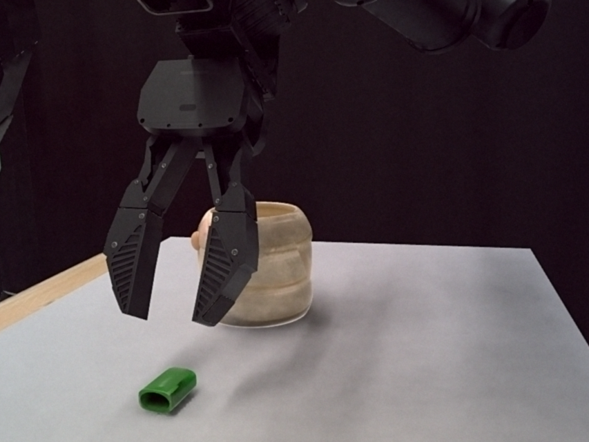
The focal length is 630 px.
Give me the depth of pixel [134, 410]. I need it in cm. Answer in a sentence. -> The estimated depth of pixel [134, 410] from the camera is 41.2 cm.
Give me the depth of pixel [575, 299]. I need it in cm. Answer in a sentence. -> The estimated depth of pixel [575, 299] from the camera is 155.7 cm.
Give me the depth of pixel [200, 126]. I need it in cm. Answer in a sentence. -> The estimated depth of pixel [200, 126] from the camera is 43.0 cm.
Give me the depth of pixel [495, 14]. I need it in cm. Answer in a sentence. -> The estimated depth of pixel [495, 14] from the camera is 63.7 cm.
